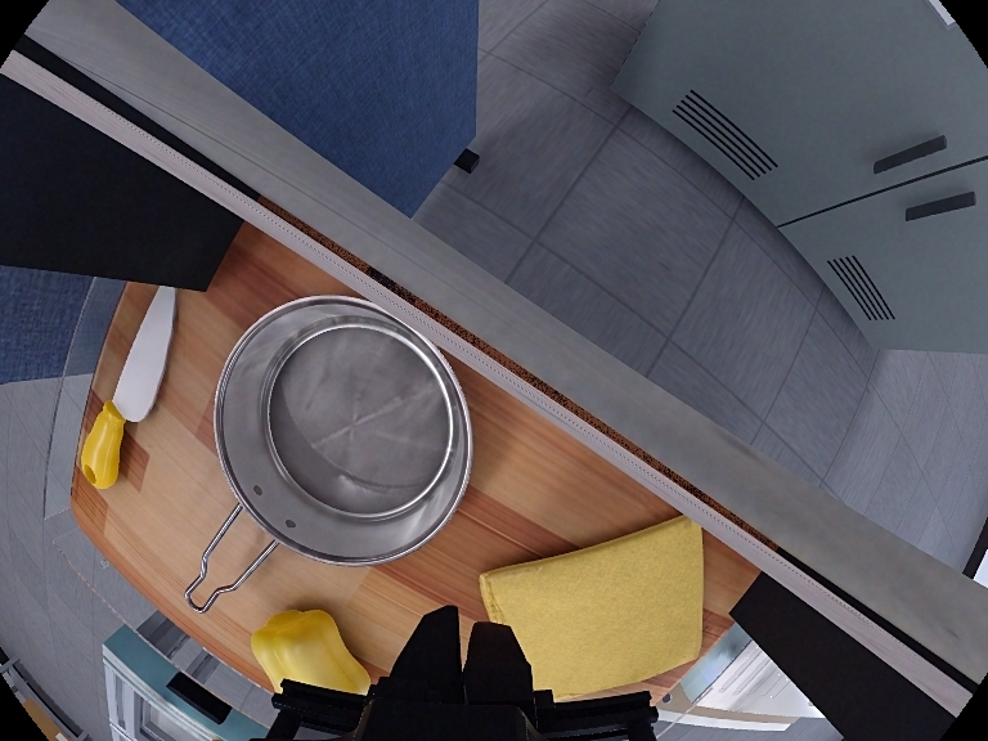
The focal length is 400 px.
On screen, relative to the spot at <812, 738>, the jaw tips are higher.
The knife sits 19 centimeters from the gripper's fingertips.
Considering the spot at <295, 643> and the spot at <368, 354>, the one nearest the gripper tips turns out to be the spot at <295, 643>.
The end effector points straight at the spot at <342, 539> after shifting 5 centimeters to the left and 2 centimeters up.
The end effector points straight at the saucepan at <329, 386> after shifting 6 centimeters to the left and 8 centimeters up.
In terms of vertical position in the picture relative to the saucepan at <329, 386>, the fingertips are further down.
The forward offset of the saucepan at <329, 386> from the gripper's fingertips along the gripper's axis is 4 centimeters.
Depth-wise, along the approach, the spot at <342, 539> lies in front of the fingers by 3 centimeters.
